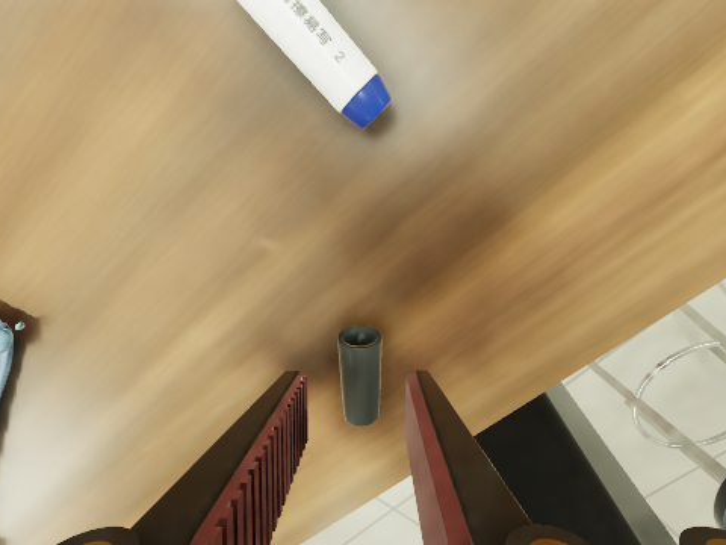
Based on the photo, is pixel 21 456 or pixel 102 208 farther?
pixel 21 456

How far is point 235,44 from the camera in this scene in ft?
0.367

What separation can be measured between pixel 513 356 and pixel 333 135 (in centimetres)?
11.2

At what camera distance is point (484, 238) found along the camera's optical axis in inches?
5.21

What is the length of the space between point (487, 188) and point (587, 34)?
0.052m

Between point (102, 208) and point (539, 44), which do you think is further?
point (102, 208)

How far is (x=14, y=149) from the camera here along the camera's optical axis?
0.126 m

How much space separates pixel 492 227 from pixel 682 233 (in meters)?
0.070

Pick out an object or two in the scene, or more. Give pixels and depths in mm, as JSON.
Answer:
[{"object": "blue-capped white marker", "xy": [368, 96], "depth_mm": 102}]

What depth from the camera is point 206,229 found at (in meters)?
0.134

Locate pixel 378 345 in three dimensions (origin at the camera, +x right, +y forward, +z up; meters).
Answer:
(0.006, 0.136, -0.027)

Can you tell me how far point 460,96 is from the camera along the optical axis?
0.377ft

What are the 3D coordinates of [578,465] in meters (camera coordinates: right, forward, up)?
(0.195, 0.325, -0.174)

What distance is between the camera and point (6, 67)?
0.116 m

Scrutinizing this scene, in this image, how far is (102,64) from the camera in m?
0.115

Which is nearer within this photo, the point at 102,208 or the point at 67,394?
the point at 102,208

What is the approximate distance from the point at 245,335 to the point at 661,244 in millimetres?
162

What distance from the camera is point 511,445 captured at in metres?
0.389
